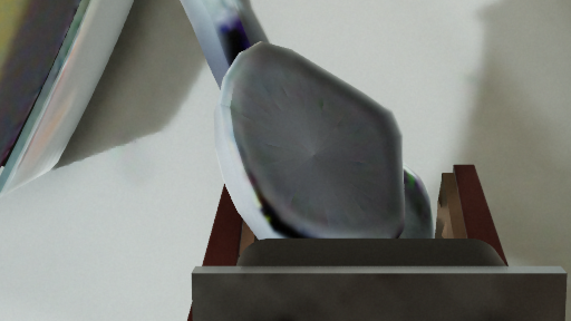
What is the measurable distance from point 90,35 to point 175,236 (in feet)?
0.213

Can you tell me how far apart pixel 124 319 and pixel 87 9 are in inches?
3.72

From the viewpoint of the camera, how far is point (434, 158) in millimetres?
253

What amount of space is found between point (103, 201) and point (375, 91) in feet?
0.256

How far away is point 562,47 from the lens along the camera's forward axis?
25.0cm

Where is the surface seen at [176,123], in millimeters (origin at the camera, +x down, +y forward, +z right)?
(-10, 254, -29)

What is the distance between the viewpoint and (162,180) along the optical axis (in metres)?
0.255

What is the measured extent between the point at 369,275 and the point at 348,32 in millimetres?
187

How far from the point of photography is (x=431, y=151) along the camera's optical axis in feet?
0.830

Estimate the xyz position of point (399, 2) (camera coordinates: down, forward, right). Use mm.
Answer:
(-41, 249, 30)

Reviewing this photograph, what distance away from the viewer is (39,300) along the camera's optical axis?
0.259 metres

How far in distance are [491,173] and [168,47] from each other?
9.2cm

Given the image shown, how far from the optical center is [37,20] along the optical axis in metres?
0.204

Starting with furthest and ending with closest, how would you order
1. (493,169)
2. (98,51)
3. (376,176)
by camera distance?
(493,169) > (98,51) > (376,176)

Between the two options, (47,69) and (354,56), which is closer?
(47,69)

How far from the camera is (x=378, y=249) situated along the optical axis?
3.20 inches

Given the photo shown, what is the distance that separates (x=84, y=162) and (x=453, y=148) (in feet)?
0.322

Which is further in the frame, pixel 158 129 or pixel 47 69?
pixel 158 129

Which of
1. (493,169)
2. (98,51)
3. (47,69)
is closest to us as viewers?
(47,69)

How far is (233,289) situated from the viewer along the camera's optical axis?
0.225ft

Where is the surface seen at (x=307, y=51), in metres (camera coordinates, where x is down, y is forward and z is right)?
(-0.029, 0.251, 0.006)

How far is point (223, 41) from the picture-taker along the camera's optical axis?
5.74 inches

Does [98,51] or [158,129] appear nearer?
[98,51]
